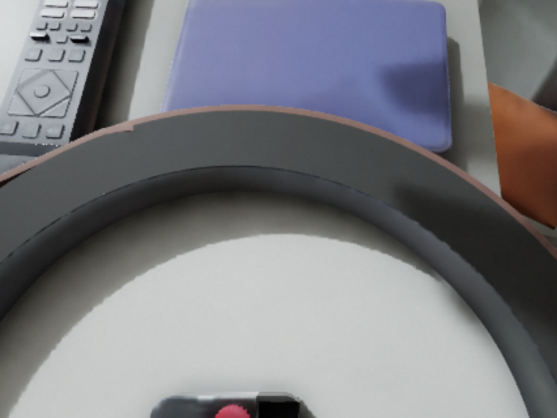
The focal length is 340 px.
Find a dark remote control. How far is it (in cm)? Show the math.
Location: (71, 12)
Endpoints: (22, 48), (105, 78)
Apparent size = √((105 - 22)² + (78 - 48)²) = 88 px
True size ≈ 4.8 cm
Depth = focal length · true size / apparent size = 340 · 4.8 / 88 = 18.5 cm
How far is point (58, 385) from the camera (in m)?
0.144
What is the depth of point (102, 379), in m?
0.144
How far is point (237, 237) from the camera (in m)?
0.162
